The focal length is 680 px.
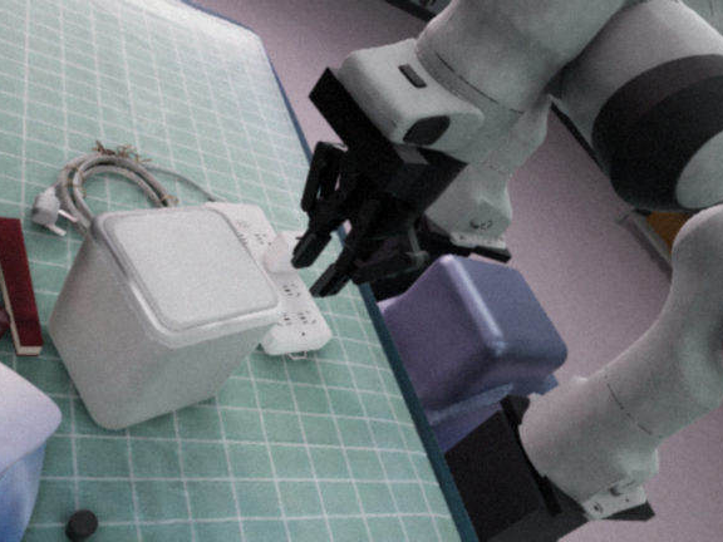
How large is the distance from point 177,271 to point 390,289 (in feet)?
2.50

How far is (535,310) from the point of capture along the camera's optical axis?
1.16 meters

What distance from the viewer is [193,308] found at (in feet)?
1.79

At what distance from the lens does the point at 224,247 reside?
618 mm

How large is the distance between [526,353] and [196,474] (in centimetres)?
61.4

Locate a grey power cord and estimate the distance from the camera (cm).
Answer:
(190,180), 89.4 cm

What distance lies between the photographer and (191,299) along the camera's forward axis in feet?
1.80

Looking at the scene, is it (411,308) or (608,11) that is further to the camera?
(411,308)

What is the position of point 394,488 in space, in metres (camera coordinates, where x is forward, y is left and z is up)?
(0.743, -0.036, -0.237)

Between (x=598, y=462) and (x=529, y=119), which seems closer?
(x=598, y=462)

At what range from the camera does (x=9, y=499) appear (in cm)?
47.4

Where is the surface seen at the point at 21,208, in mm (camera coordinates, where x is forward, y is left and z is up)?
(700, 360, 66)

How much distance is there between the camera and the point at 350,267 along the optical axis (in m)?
0.54

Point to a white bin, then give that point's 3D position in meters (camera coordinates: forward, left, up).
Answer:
[152, 379], at (0.544, 0.170, -0.088)

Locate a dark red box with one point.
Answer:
[24, 316]

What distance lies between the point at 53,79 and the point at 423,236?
0.64 metres

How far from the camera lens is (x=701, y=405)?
0.80m

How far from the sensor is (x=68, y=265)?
0.69 metres

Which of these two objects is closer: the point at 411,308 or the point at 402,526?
the point at 402,526

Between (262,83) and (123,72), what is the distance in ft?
0.98
